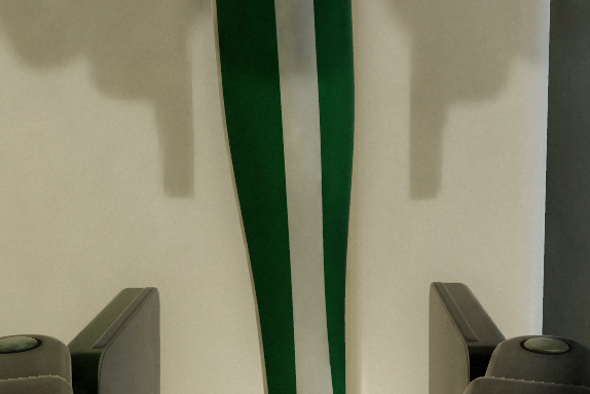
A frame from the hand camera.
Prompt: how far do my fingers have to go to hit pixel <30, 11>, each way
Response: 0.06 m to the left, 0.06 m up and 0.04 m forward

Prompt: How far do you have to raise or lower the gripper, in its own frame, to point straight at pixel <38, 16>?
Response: 0.06 m up

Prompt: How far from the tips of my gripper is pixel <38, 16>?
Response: 0.09 m

